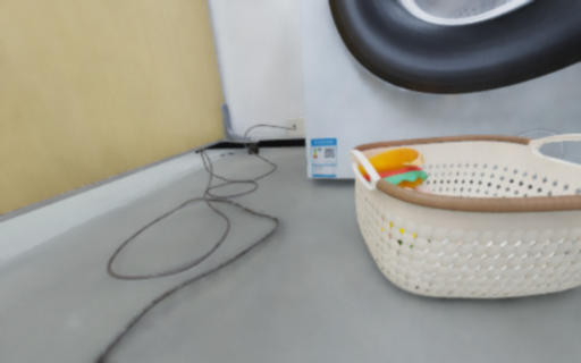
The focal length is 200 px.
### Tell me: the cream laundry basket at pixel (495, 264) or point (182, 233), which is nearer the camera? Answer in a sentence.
Comparing the cream laundry basket at pixel (495, 264) and point (182, 233), the smaller distance from the camera belongs to the cream laundry basket at pixel (495, 264).

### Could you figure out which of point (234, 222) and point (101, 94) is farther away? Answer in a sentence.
Of the two, point (234, 222) and point (101, 94), the farther is point (101, 94).

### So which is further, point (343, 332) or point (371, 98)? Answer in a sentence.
Seen from the camera, of point (343, 332) and point (371, 98) the further one is point (371, 98).

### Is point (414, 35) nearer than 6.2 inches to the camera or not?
nope

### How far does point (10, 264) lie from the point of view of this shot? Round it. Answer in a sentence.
The distance from the camera to point (10, 264) is 15 inches.

